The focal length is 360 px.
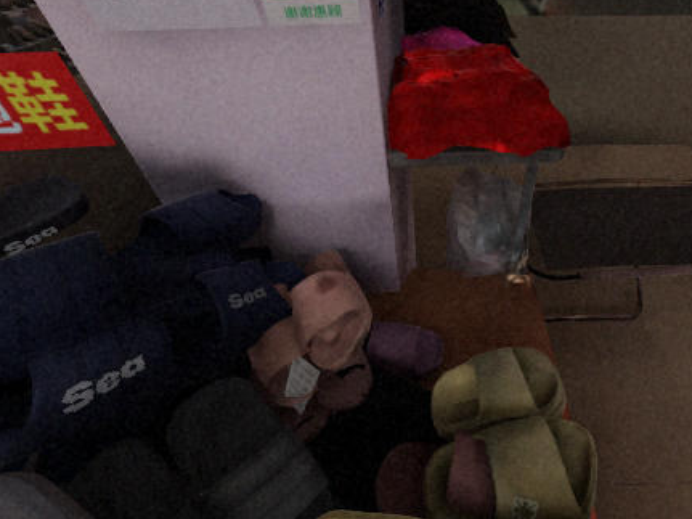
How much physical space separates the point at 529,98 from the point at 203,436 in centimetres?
64.9

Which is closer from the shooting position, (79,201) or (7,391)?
(7,391)

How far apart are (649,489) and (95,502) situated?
144.9 cm

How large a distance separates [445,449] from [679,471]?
4.211ft

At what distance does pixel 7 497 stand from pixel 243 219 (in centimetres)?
35.5

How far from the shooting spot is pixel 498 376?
428 millimetres

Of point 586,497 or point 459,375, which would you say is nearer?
point 586,497

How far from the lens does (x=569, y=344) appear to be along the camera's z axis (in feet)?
4.637

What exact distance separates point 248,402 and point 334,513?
7.39 inches

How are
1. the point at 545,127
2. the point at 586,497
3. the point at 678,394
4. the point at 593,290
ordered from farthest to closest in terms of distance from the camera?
the point at 593,290, the point at 678,394, the point at 545,127, the point at 586,497

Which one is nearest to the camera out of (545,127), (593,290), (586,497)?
(586,497)

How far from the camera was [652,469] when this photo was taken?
1080 millimetres

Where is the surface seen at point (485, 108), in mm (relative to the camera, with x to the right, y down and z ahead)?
(235, -250, 509)

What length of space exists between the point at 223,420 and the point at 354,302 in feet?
0.663

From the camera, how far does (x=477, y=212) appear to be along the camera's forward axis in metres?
0.775

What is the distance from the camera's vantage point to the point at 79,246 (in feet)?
1.539

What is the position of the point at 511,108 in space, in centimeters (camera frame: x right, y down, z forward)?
(28.2, -25.5, 51.1)

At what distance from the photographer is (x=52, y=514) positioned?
39.2 cm

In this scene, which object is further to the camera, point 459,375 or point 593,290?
point 593,290

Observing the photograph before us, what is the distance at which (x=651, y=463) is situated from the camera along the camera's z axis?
3.579 ft

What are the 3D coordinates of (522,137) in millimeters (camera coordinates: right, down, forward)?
(307, -211, 522)

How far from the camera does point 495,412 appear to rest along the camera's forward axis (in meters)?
0.418

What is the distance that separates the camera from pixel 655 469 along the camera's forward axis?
107.7 cm
